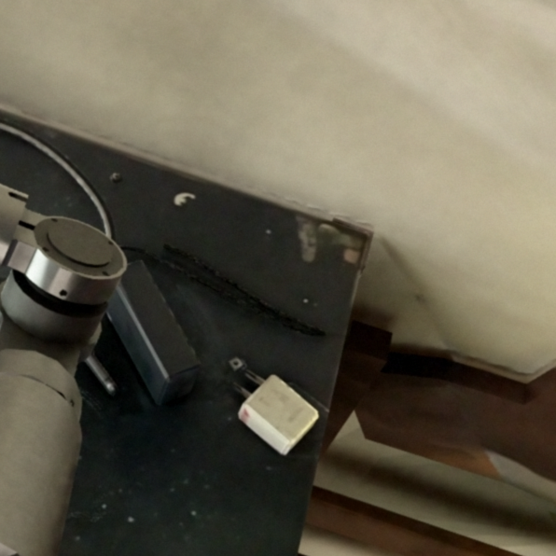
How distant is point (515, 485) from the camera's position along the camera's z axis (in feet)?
3.884

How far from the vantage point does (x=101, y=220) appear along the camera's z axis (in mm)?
921

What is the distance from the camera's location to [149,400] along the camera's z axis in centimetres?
85.5

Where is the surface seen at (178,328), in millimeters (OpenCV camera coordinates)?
(-68, 35, 840)

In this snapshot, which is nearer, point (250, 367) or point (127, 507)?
point (127, 507)

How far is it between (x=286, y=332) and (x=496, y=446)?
0.317 m

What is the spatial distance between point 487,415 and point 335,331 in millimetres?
242

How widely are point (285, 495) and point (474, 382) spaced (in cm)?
29.0

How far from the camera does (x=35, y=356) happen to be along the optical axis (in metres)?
0.612

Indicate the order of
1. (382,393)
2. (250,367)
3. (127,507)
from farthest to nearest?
1. (382,393)
2. (250,367)
3. (127,507)

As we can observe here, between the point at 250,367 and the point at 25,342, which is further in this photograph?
the point at 250,367

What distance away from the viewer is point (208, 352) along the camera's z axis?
2.908 feet

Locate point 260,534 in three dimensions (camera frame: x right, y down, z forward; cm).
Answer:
(-1.2, 17.0, 82.3)

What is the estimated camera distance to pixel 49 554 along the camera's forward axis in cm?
52.0

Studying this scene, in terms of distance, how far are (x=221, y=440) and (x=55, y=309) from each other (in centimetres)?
22.6

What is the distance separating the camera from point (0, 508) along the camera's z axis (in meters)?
0.508

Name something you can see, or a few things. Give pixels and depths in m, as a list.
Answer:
- thin dark cord [316,330]: 0.914 m
- black power adapter [159,328]: 0.836 m
- reddish-brown wooden chair [447,411]: 1.108 m
- white wall charger [279,411]: 0.850 m

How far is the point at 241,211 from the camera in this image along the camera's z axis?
0.955m
